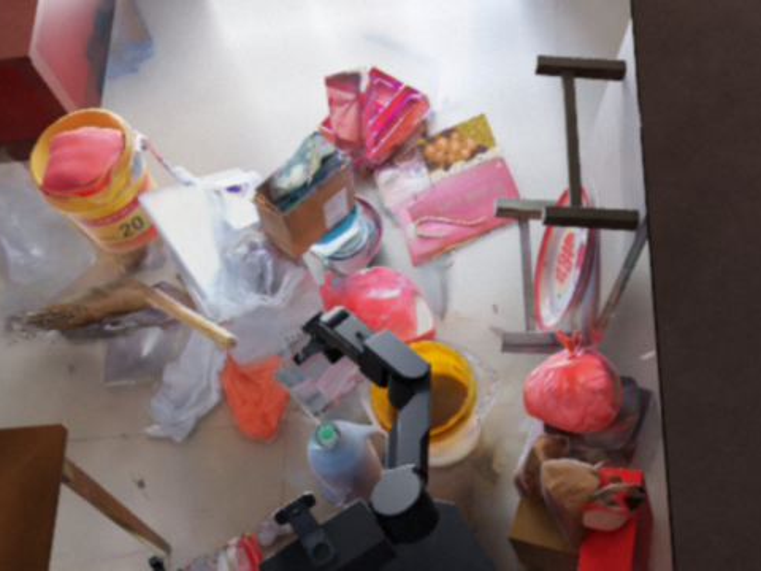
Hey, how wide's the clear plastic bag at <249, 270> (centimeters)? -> 22 cm
